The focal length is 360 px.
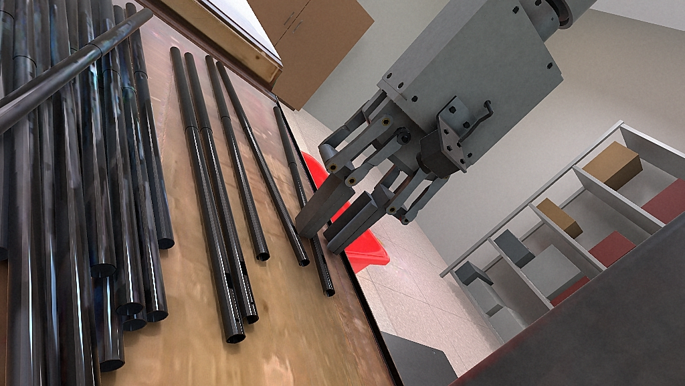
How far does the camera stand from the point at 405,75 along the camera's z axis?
0.240m

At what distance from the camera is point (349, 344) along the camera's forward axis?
229 mm

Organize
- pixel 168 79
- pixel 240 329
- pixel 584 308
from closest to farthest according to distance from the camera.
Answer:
pixel 240 329
pixel 168 79
pixel 584 308

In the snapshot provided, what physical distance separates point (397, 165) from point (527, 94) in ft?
0.342

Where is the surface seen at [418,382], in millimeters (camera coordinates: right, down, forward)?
(149, 371, 701)

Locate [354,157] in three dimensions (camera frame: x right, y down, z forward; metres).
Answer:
(0.009, -0.028, 0.288)

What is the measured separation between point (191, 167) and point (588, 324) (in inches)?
16.28

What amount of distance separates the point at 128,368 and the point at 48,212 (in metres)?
0.067

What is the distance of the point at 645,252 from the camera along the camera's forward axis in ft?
1.203

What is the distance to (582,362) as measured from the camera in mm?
363

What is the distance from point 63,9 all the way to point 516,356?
534 millimetres

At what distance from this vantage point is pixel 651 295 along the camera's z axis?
1.144ft

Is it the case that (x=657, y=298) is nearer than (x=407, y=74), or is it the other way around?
(x=407, y=74)

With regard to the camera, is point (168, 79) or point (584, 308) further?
point (584, 308)

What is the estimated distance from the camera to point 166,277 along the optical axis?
0.165m

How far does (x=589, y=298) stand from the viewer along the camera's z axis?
0.382 m

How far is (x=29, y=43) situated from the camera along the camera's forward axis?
0.202 m
